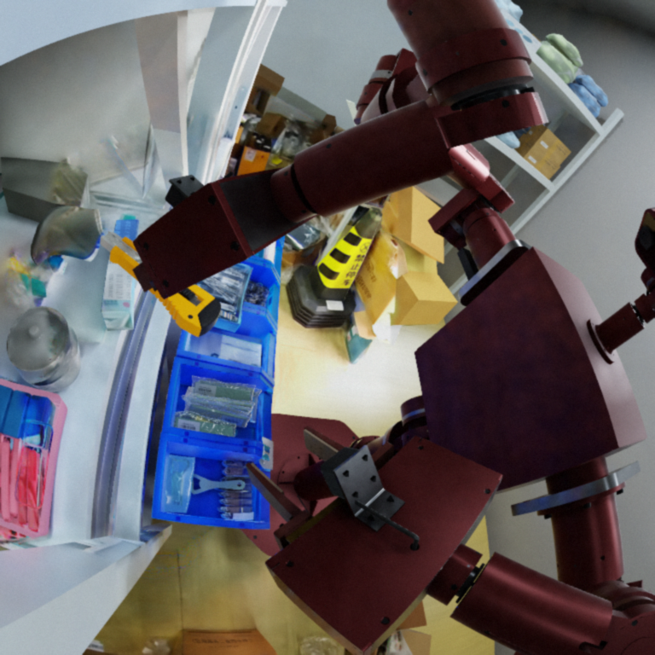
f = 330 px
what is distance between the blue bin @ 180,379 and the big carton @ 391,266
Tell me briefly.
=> Roughly 1195 mm.
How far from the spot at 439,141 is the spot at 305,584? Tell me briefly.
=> Approximately 236 mm.
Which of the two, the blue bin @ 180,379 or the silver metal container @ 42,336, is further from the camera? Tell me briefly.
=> Probably the blue bin.
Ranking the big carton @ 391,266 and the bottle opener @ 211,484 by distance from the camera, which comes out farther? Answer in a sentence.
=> The big carton is farther.
